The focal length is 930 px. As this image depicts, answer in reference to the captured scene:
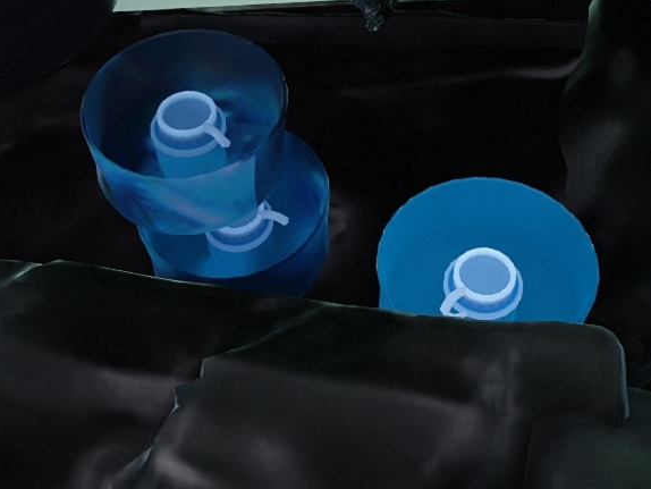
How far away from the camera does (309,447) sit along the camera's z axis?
6.29 inches

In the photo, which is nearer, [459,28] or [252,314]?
[252,314]

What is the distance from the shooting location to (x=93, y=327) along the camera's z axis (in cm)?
17.2

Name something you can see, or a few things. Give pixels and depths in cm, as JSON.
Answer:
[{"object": "blue cap", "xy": [167, 109], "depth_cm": 25.4}]

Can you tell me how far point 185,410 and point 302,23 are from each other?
207 millimetres

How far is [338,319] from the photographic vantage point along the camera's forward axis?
0.179m

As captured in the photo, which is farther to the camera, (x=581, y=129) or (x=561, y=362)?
(x=581, y=129)

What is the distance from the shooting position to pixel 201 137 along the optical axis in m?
0.249

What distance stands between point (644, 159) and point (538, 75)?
74mm

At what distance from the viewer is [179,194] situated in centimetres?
23.6

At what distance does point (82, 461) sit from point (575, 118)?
167 millimetres

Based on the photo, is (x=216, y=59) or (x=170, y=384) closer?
(x=170, y=384)

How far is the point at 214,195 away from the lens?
23.9 cm

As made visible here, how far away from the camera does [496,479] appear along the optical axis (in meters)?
0.164

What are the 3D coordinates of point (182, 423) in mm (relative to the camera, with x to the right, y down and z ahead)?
(-23, 28, 148)

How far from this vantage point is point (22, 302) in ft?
0.542

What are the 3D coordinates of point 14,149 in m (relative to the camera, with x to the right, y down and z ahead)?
(-0.103, -0.031, 0.308)

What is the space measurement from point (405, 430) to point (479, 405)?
1.5 cm
